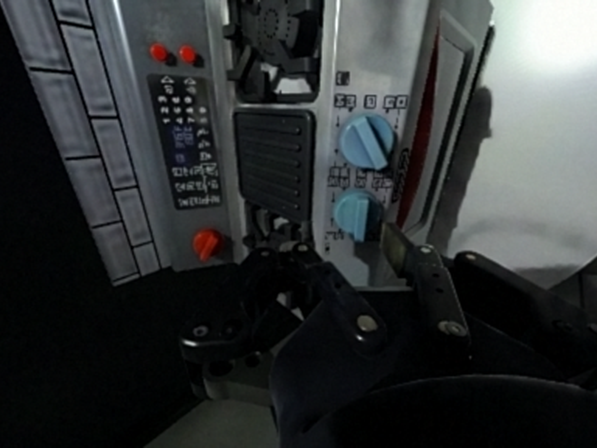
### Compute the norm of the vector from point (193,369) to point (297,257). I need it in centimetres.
Roughly 5.9 cm.

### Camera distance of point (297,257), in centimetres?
Roughly 11.6 cm.

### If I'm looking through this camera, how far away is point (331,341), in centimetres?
Roughly 7.4 cm.

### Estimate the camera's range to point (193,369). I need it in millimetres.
Roughly 81 mm.

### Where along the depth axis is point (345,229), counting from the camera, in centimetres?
Roughly 21.1 cm.

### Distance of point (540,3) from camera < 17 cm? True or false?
False.

